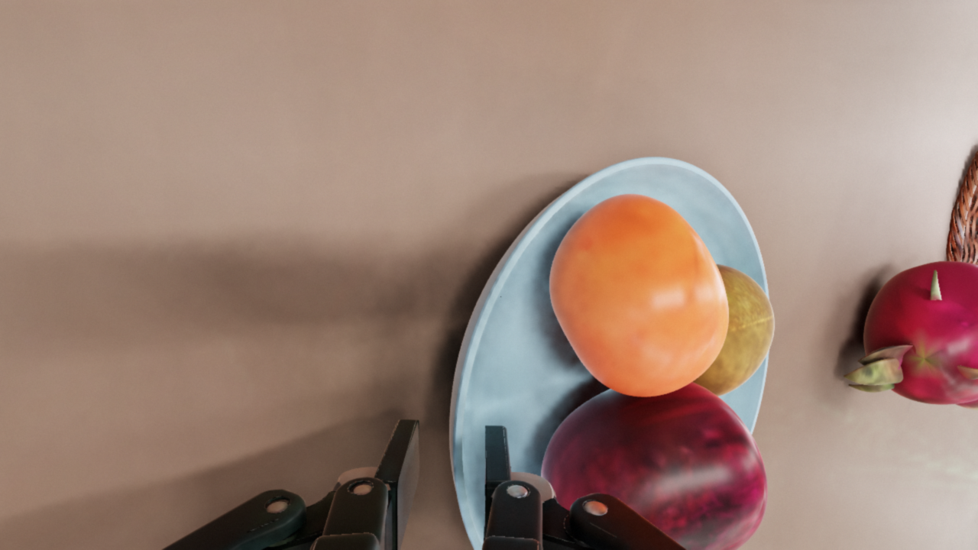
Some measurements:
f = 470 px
required lateral move for the surface at (x=938, y=262): right
Euclidean distance to the surface at (x=594, y=253) from fingertips (cm): 8.3
L/R offset from the jaws to the surface at (x=568, y=266) (cm; count right as positive): 4.0
EE-frame vertical error the surface at (x=568, y=266) (cm; use signs: + is up): 6.3
fingertip approach distance the surface at (x=568, y=266) (cm): 1.4
